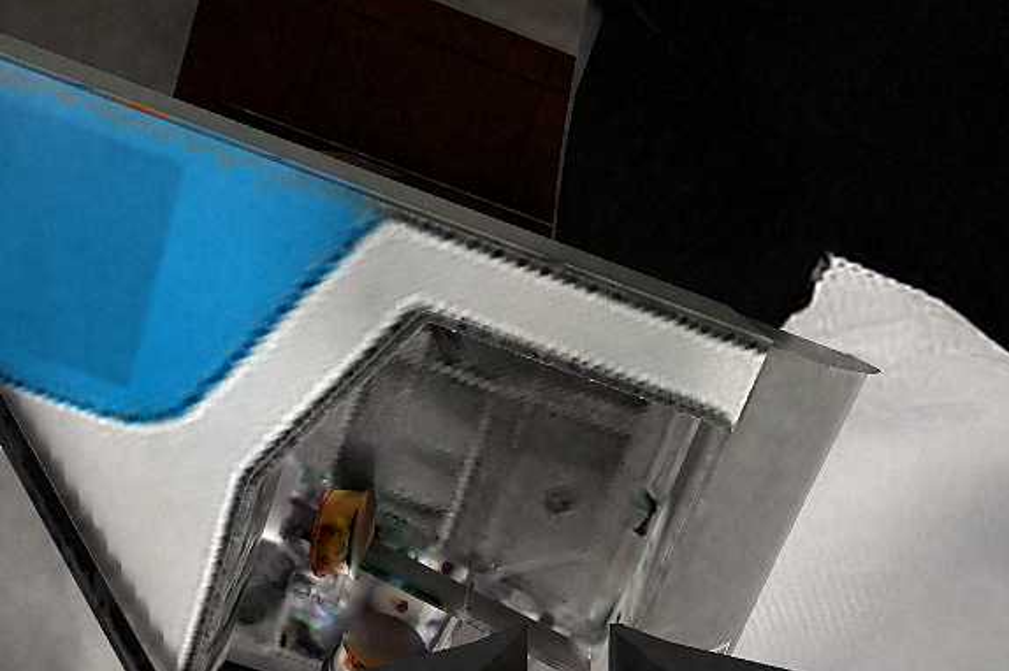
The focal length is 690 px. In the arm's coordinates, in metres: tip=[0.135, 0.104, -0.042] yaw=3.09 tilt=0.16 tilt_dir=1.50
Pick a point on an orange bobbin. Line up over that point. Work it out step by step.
Orange bobbin: at (343, 550)
Going straight down, the gripper lands at: (567, 569)
Gap right in the image ≈ -0.050 m
Gap up in the image ≈ 0.016 m
Image right, in the arm's axes = (cos(yaw), sin(yaw)) = (cos(3.09), sin(3.09)) = (-0.999, 0.052)
Image up, in the arm's axes = (-sin(yaw), cos(yaw)) = (-0.052, -0.999)
Move = gap right · image right + gap up · image up = -0.050 · (-0.999, 0.052) + 0.016 · (-0.052, -0.999) = (0.049, -0.019) m
Target = tip + move = (0.135, 0.104) + (0.049, -0.019) = (0.184, 0.085) m
Length of the move = √(0.049² + (-0.019)²) = 0.053 m
Lined up before moving (within 0.02 m)? 0.053 ≥ 0.02, so no
